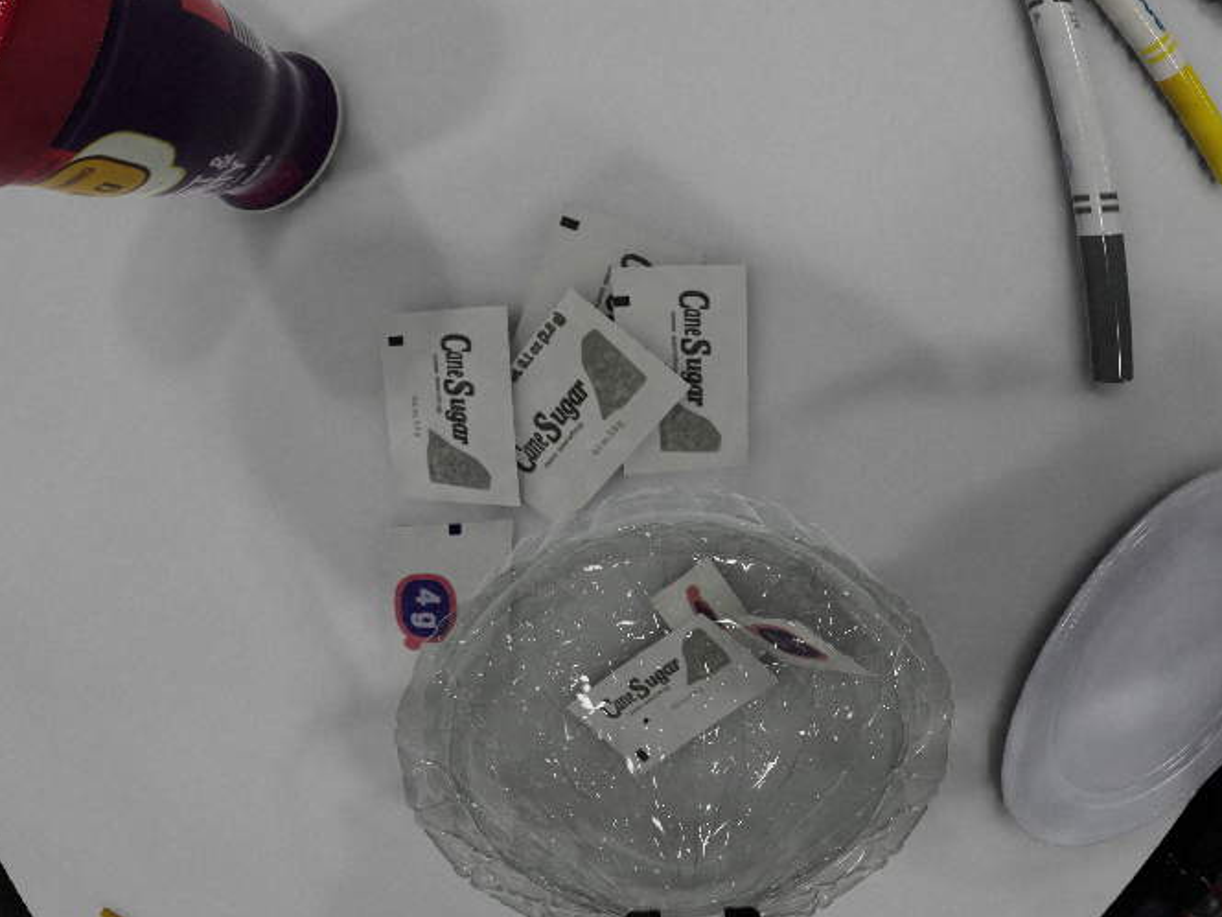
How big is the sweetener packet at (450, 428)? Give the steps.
Real size ≈ 5.4 cm
Endpoints: (442, 309), (455, 500)
Size in the image = √((455 − 442)² + (500 − 309)²) = 191 px
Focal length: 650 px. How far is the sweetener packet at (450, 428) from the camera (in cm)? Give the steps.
Distance from the camera = focal length × real size / size in the image = 650 × 5.4 / 191 = 18.4 cm
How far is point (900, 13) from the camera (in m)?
0.14
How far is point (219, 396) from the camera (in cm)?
17.7
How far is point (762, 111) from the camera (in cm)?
15.5
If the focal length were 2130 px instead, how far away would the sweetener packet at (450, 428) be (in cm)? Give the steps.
Distance from the camera = focal length × real size / size in the image = 2130 × 5.4 / 191 = 60.2 cm
